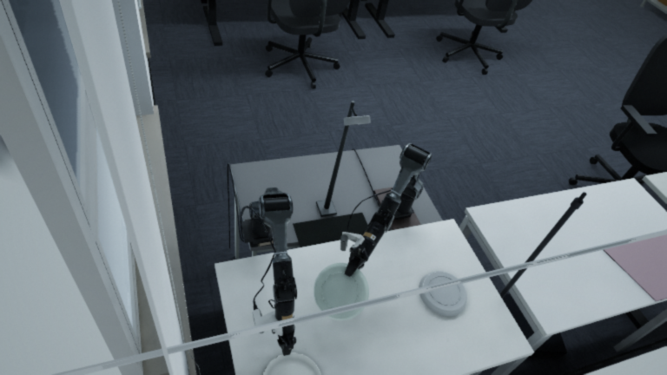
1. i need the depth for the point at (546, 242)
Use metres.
1.5m
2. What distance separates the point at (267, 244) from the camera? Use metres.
1.8m
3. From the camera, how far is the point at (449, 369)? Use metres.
1.5m
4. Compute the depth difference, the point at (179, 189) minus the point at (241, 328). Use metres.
1.3m
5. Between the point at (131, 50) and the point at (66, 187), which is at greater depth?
the point at (131, 50)
